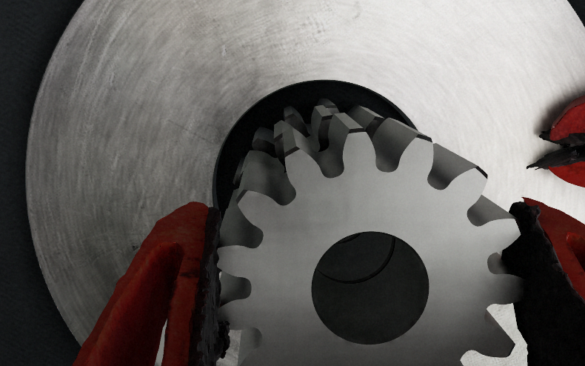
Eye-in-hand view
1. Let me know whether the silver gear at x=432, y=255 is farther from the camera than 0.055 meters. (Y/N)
Y.
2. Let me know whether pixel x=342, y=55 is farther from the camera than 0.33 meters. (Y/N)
N.
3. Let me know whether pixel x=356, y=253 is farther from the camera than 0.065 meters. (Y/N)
Y.
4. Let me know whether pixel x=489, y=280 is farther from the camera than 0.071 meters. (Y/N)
Y.
